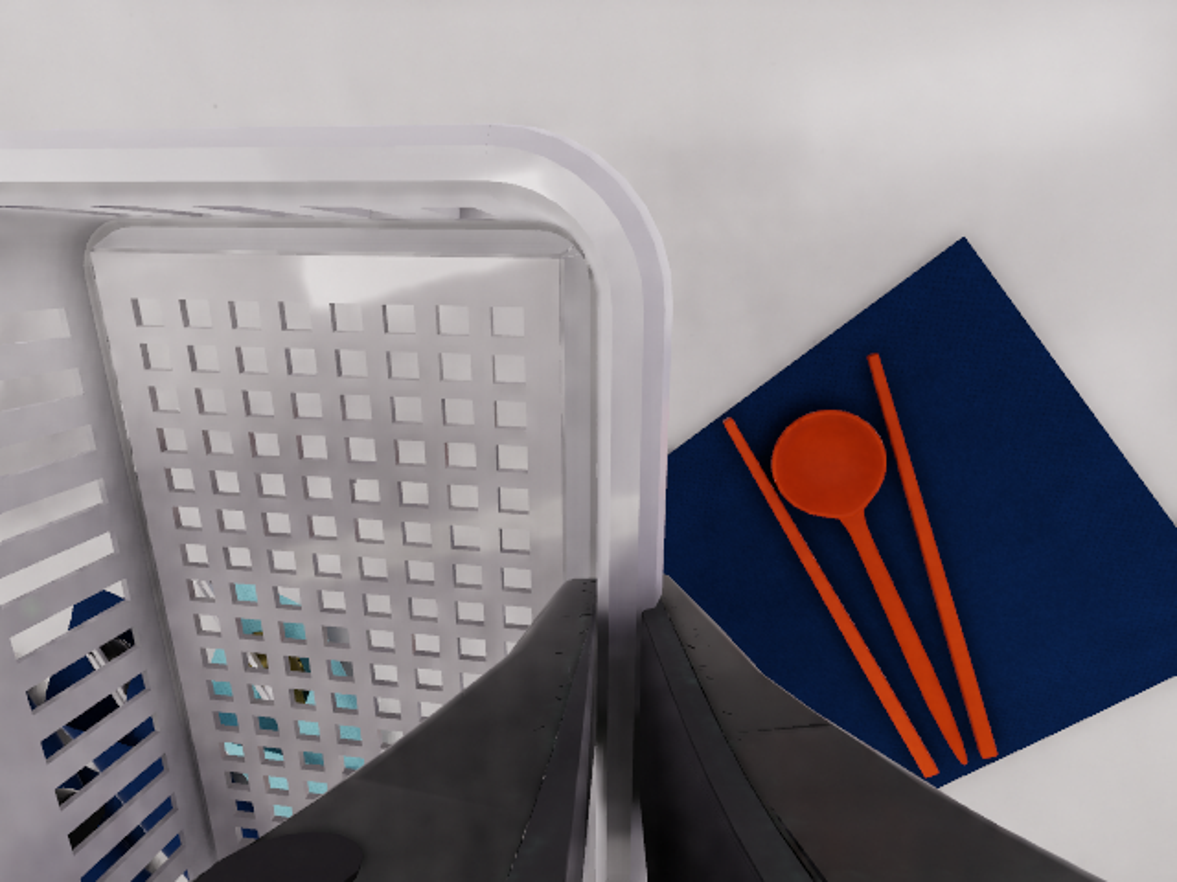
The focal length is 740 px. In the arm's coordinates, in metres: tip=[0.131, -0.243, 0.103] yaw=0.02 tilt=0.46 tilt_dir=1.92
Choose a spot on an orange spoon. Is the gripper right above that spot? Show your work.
Orange spoon: at (835, 449)
Going straight down, the gripper lands at: (679, 312)
Gap right in the image ≈ 0.064 m
Gap up in the image ≈ -0.051 m
Image right, in the arm's axes = (cos(yaw), sin(yaw)) = (cos(0.02), sin(0.02)) = (1.000, 0.020)
Image up, in the arm's axes = (-sin(yaw), cos(yaw)) = (-0.020, 1.000)
Move = gap right · image right + gap up · image up = 0.064 · (1.000, 0.020) + (-0.051) · (-0.020, 1.000) = (0.065, -0.050) m
New position = tip + move = (0.131, -0.243) + (0.065, -0.050) = (0.196, -0.293) m
Distance to move = √(0.065² + (-0.050)²) = 0.082 m
Lined up (within 0.02 m)? 0.082 ≥ 0.02, so no
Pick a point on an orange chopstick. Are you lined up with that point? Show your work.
Orange chopstick: at (938, 572)
Going straight down, the gripper lands at: (679, 312)
Gap right in the image ≈ 0.108 m
Gap up in the image ≈ -0.099 m
Image right, in the arm's axes = (cos(yaw), sin(yaw)) = (cos(0.02), sin(0.02)) = (1.000, 0.020)
Image up, in the arm's axes = (-sin(yaw), cos(yaw)) = (-0.020, 1.000)
Move = gap right · image right + gap up · image up = 0.108 · (1.000, 0.020) + (-0.099) · (-0.020, 1.000) = (0.110, -0.097) m
New position = tip + move = (0.131, -0.243) + (0.110, -0.097) = (0.241, -0.340) m
Distance to move = √(0.110² + (-0.097)²) = 0.147 m
Lined up (within 0.02 m)? 0.147 ≥ 0.02, so no
